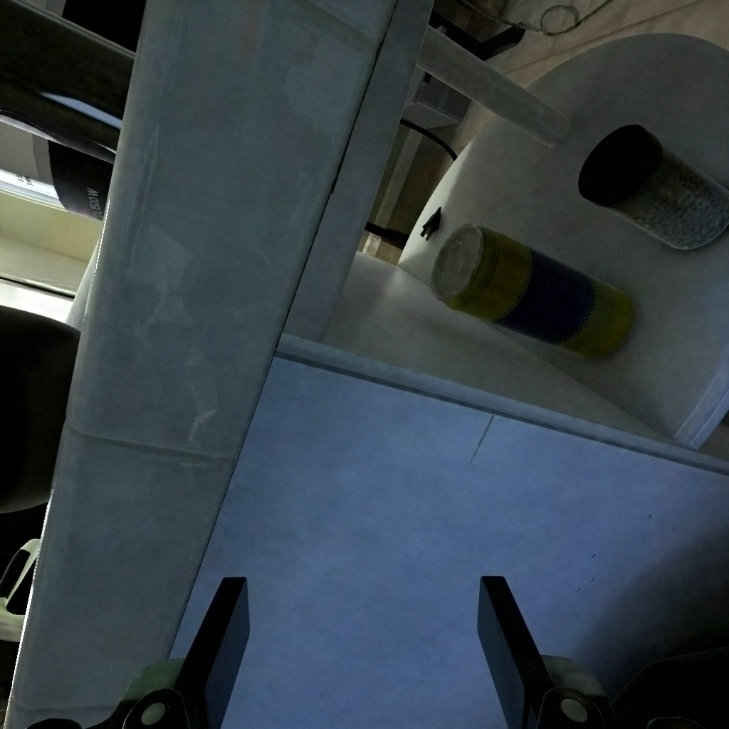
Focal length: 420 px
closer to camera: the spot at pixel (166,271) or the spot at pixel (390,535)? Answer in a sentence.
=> Of the spot at pixel (166,271) and the spot at pixel (390,535), the one in front from the camera's view is the spot at pixel (166,271).
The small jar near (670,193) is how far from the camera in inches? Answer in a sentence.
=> From the lens, the small jar near (670,193) is about 9.8 in away.
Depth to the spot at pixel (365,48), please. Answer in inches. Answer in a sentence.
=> The spot at pixel (365,48) is at a depth of 5.0 in.
